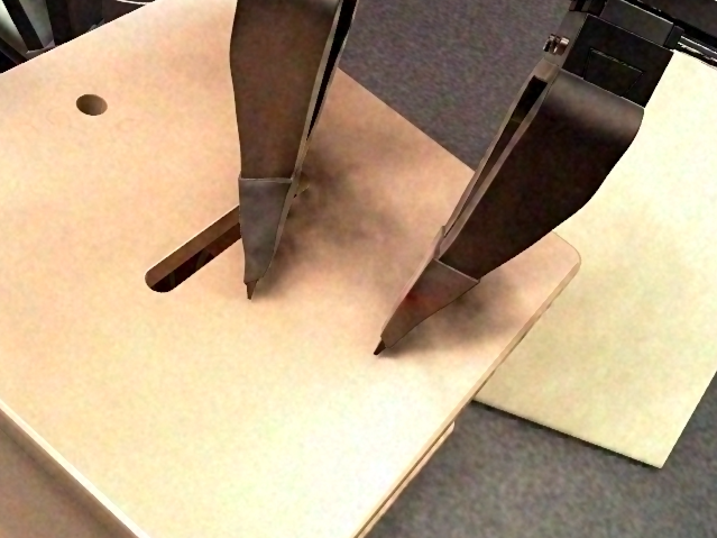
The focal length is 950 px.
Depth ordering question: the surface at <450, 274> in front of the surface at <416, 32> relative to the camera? yes
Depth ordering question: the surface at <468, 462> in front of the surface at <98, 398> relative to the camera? no
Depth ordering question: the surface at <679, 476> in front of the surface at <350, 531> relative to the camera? no
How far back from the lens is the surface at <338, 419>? 22.1 centimeters
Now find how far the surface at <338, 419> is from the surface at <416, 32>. 33.3 centimeters
